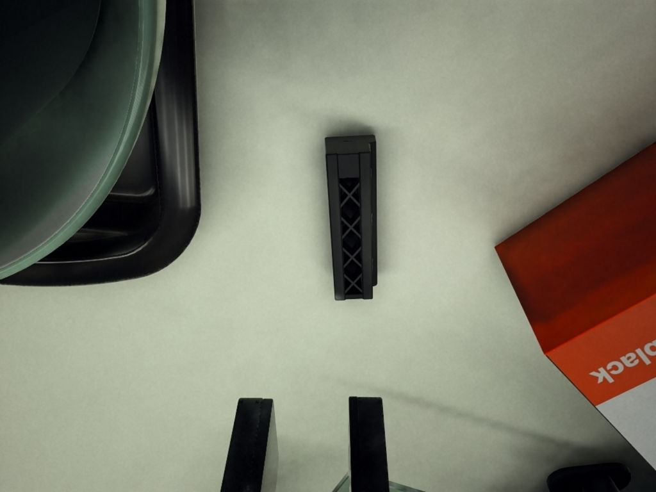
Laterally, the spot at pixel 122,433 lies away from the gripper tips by 111 mm to the left.
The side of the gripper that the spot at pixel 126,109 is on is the left.
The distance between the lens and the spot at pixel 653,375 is 176 mm.
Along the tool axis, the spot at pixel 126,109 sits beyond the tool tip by 57 mm.
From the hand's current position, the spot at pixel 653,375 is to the right.
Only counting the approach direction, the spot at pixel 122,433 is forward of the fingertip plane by 115 mm.
